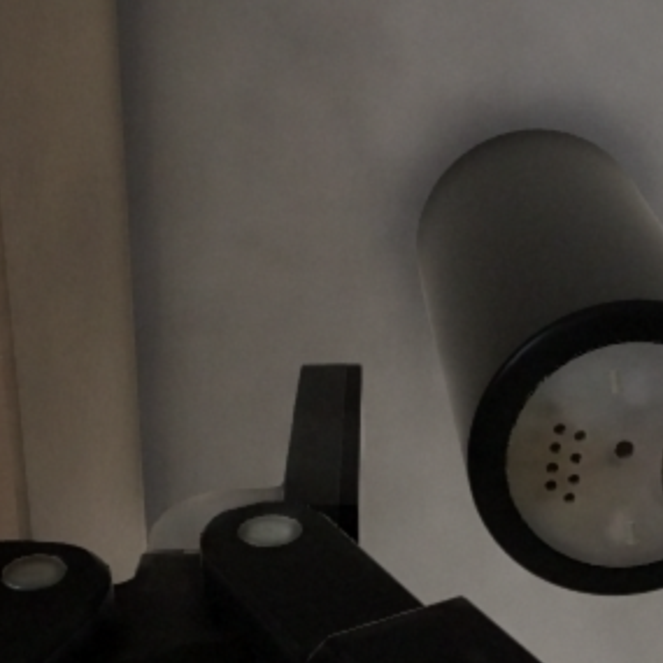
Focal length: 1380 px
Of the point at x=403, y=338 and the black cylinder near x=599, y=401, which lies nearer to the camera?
The black cylinder near x=599, y=401.
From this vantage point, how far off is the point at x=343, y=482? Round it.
Around 5 inches.
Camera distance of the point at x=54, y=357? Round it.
Around 8 inches.
